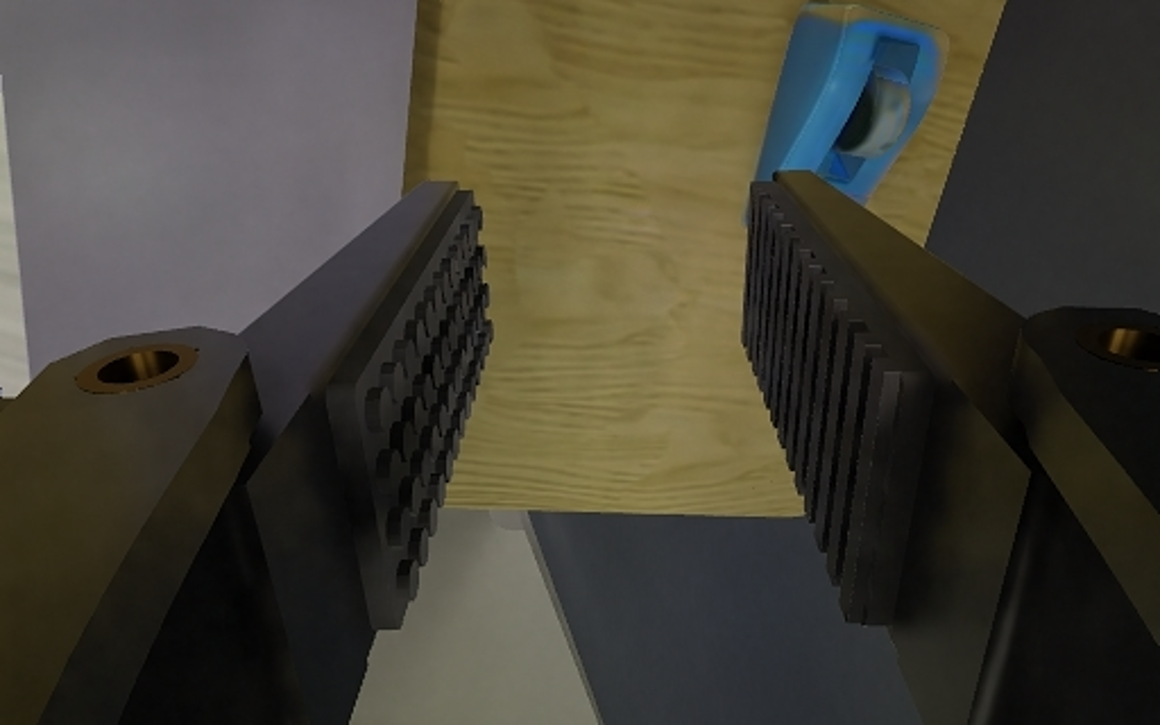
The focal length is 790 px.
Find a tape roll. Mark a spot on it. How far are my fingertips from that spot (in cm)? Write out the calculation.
Where the fingertips would meet: at (616, 270), depth ~ 10.3 cm
Tape roll: at (873, 125), depth ~ 33.2 cm
Ahead = object depth - fingertip depth = 33.2 - 10.3 = 22.9 cm
Right of the fingertips ~ 11.8 cm
Down from the fingertips ~ -8.7 cm
Total distance = sqrt(ahead**2 + right**2 + down**2) = sqrt(22.9**2 + 11.8**2 + (-8.7)**2) = 27.2 cm
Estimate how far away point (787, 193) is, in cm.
9.1
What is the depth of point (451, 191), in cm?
9.7
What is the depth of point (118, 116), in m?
0.16
